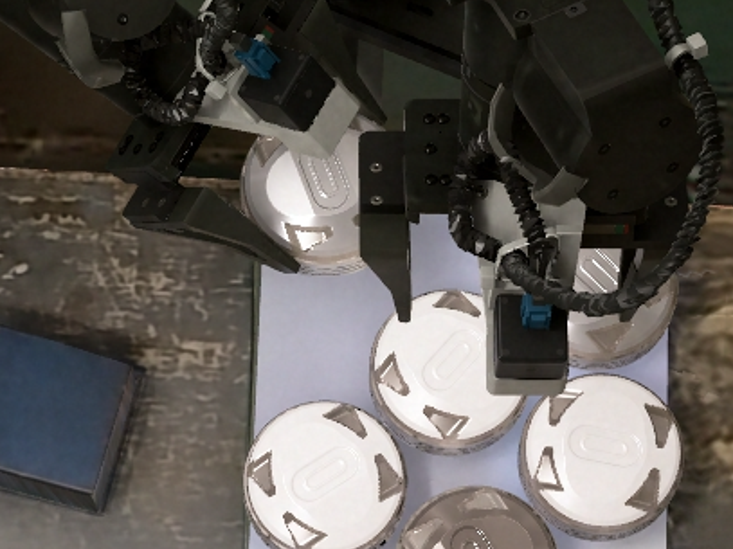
Depth reading at the dark blue block seen at (33, 402)? Reply in plain English.
=> Close to 5.4 feet.
Pixel (640, 429) to the dark blue block seen at (33, 402), how far? Reply in plain English.
=> About 1.0 feet, straight-line.
Need depth of pixel (231, 108) from the camera. Reply in plain English.
=> Its depth is about 4.9 feet.
For this image, is the camera closer to pixel (67, 400) or not, when compared with pixel (533, 292)? Answer yes or no.
=> no
How far does pixel (328, 81) lie from the point of view of this shot? Reply in plain English.
=> Somewhere near 4.8 feet.
Who's farther from the camera here, pixel (413, 369) or pixel (514, 80)? Reply in plain English.
=> That would be pixel (413, 369).
What's the spatial distance between pixel (413, 369) and pixel (514, 80)? Reply in plain English.
=> It comes to 1.2 feet.
Tell me if pixel (640, 429) is nearer to the camera than 7.9 feet. Answer yes or no.
=> yes
